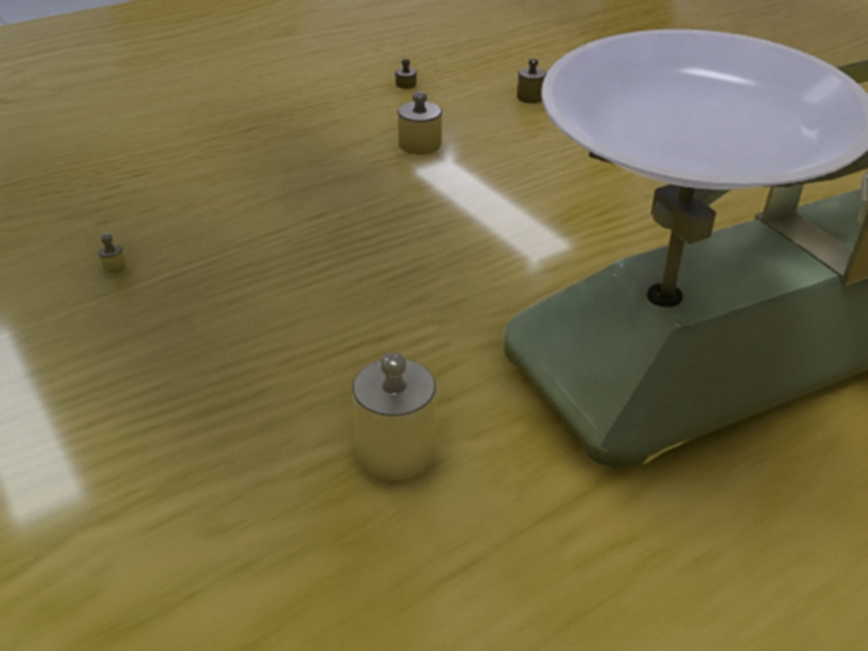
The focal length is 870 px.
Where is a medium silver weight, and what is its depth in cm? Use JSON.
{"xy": [418, 114], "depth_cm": 39.4}
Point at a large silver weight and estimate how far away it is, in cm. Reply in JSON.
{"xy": [387, 392], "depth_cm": 23.9}
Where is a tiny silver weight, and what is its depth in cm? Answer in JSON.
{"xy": [109, 257], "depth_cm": 32.3}
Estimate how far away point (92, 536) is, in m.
0.23
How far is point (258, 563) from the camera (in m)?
0.23
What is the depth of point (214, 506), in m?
0.24
